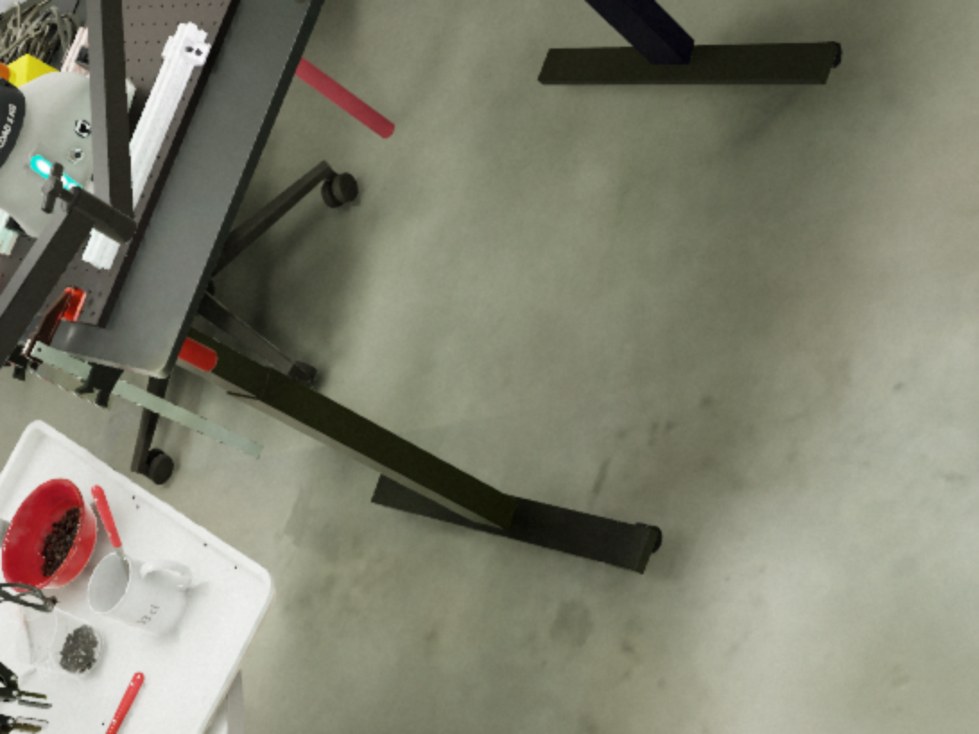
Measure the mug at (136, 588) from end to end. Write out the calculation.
True size ≈ 12.4 cm
Edge pixels: (92, 574), (188, 606)
Size in pixels = √((188 - 92)² + (606 - 574)²) = 101 px
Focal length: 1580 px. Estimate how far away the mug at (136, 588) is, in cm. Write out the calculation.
Depth = focal length · true size / size in pixels = 1580 · 12.4 / 101 = 194.0 cm
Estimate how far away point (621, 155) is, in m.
2.84
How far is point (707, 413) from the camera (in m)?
2.51
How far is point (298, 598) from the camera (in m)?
2.93
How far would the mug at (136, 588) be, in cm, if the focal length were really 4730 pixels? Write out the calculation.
Depth = focal length · true size / size in pixels = 4730 · 12.4 / 101 = 580.7 cm
